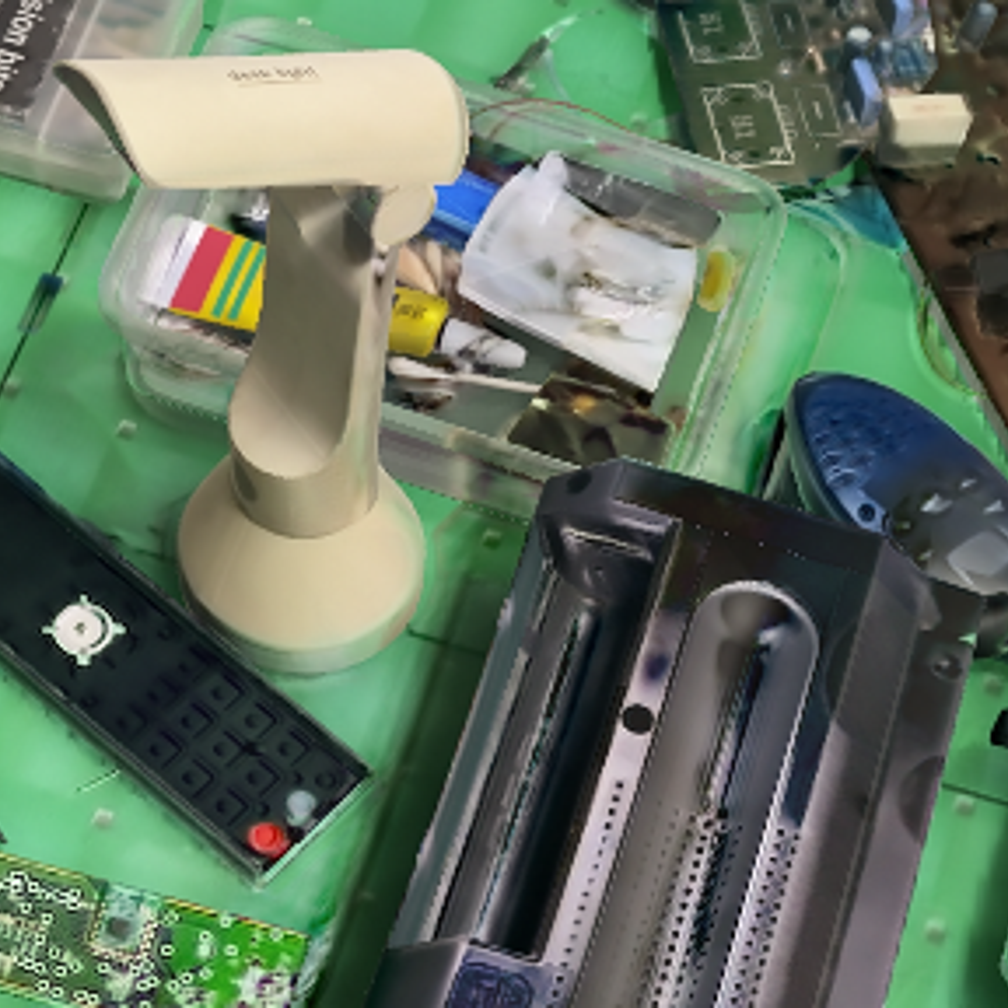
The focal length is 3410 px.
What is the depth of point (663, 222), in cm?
98.5
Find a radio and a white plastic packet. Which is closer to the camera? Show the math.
Radio: at (712, 785), depth ≈ 84.2 cm
White plastic packet: at (540, 285), depth ≈ 96.1 cm
Depths: 84.2 < 96.1
Closer to the camera: radio
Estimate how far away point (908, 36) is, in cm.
105.3
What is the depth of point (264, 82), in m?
0.753
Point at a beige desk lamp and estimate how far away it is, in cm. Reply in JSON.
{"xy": [302, 481], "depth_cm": 86.5}
